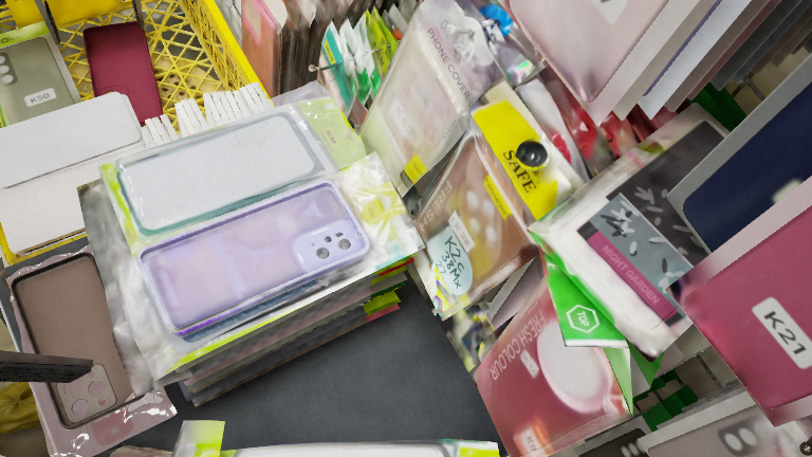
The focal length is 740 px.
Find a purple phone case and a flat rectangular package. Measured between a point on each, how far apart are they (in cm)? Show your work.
Purple phone case: pixel (242, 260), depth ~ 59.4 cm
Flat rectangular package: pixel (233, 156), depth ~ 65.4 cm
Difference across the image ~ 9.3 cm
Depth difference = 65.4 - 59.4 = 6.0 cm
Total distance = sqrt(difference across the image**2 + depth difference**2) = sqrt(9.3**2 + 6.0**2) = 11.1 cm
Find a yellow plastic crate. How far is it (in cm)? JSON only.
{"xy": [244, 69], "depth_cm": 88.3}
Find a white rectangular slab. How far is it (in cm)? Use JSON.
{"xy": [56, 152], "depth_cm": 78.6}
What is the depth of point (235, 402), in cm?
68.7
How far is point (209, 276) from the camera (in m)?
0.584
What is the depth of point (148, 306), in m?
0.576
